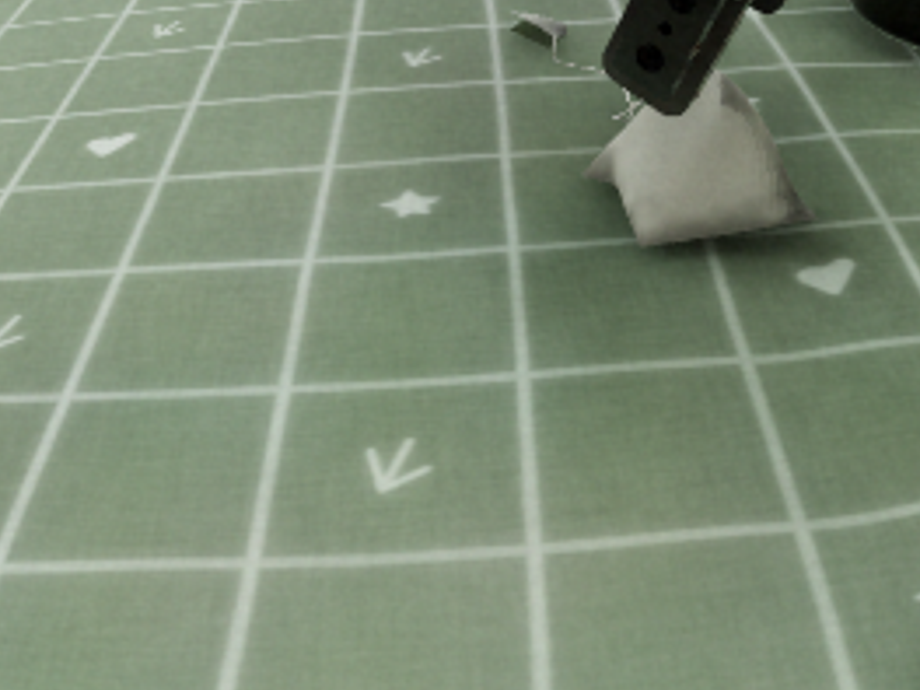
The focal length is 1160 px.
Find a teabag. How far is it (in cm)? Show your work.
Location: (694, 148)
Opposite edges: (628, 216), (772, 139)
Apparent span = √((772 - 628)² + (216 - 139)²) = 163 px
Real span ≈ 4.0 cm
Depth = focal length × real span / apparent span = 1160 × 4.0 / 163 = 28.5 cm
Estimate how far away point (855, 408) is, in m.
0.221
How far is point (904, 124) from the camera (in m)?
0.324
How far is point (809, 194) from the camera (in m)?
0.295
